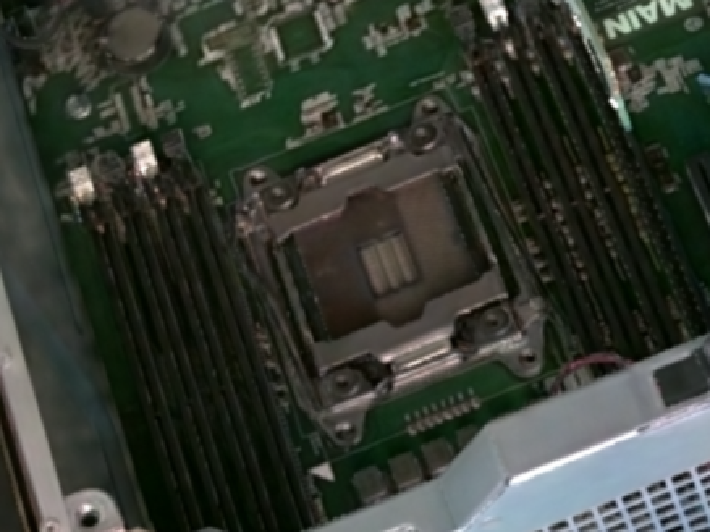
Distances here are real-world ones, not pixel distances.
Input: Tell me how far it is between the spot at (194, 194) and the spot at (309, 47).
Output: roughly 6.0 cm
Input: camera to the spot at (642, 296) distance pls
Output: roughly 92.5 cm
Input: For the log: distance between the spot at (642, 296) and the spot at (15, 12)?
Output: roughly 23.7 cm
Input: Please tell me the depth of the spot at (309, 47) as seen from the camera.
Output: roughly 100.7 cm
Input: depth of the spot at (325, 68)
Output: roughly 100.1 cm
